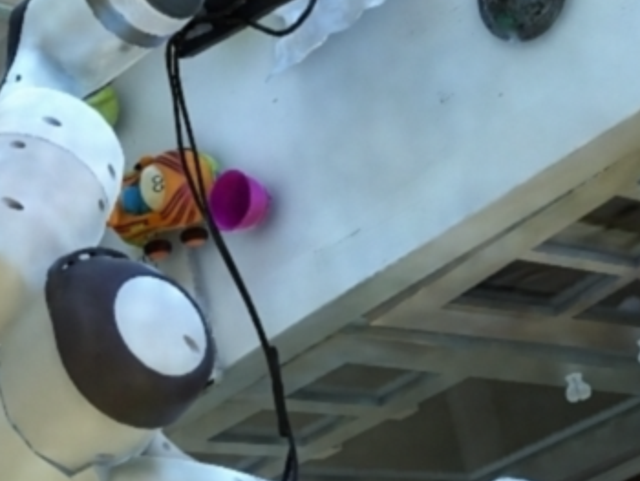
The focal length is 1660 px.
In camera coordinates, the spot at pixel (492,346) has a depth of 1.8 m.
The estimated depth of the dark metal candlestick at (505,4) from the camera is 1.4 m.
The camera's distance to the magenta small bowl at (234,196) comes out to 1.6 m.
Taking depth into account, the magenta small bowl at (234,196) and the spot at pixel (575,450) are 0.9 m apart.
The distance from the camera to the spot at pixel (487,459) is 2.3 m.
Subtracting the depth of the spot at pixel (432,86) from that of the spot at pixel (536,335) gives 0.3 m.
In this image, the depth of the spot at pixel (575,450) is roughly 2.3 m.
